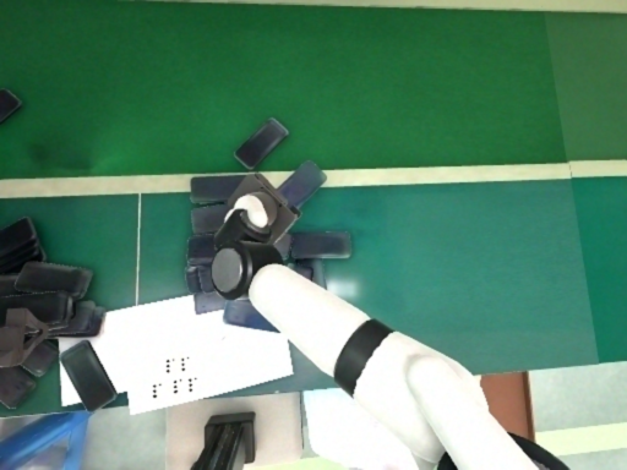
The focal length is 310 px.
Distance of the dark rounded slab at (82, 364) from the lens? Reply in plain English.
Estimated at 55.1 cm.
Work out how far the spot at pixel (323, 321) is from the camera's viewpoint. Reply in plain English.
I'd say 25.9 cm.
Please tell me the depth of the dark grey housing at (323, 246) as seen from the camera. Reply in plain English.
The camera is 62.0 cm from the dark grey housing at (323, 246).
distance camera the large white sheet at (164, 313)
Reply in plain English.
Estimated at 58.2 cm.
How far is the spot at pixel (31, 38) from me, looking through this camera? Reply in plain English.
It's about 65.4 cm away.
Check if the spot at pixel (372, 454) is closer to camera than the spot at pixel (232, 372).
No.
